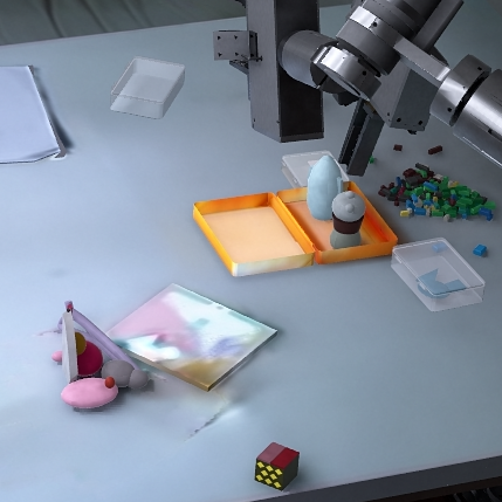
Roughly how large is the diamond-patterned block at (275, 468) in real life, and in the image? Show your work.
Actual size: about 3.9 cm
Opposite edges: (269, 485), (284, 447)
Size in pixels = sqrt((284 - 269)^2 + (485 - 447)^2) = 41 px
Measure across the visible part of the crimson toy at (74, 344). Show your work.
Actual size: about 6.7 cm
Opposite edges: (62, 314), (87, 375)
Size in pixels = sqrt((87 - 62)^2 + (375 - 314)^2) = 66 px
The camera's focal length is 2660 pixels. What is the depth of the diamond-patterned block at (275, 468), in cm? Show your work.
Distance from the camera = focal length * actual size / size in pixels = 2660 * 3.9 / 41 = 253.0 cm
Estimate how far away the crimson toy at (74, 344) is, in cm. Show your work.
Distance from the camera = focal length * actual size / size in pixels = 2660 * 6.7 / 66 = 270.0 cm
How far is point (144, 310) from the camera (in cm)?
267.4
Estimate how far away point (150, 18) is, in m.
3.971
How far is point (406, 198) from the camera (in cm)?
290.4
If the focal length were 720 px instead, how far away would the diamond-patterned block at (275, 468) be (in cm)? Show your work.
Distance from the camera = focal length * actual size / size in pixels = 720 * 3.9 / 41 = 68.5 cm
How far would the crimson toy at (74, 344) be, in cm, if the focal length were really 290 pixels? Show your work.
Distance from the camera = focal length * actual size / size in pixels = 290 * 6.7 / 66 = 29.4 cm
